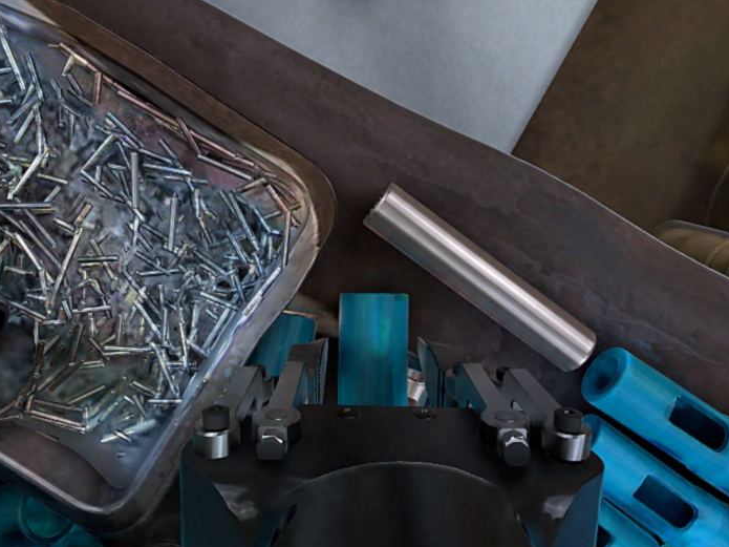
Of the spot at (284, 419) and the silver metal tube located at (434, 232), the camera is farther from the silver metal tube located at (434, 232).
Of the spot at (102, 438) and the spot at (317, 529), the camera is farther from the spot at (102, 438).
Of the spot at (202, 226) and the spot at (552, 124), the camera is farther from the spot at (552, 124).
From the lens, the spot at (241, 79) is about 239 millimeters away.
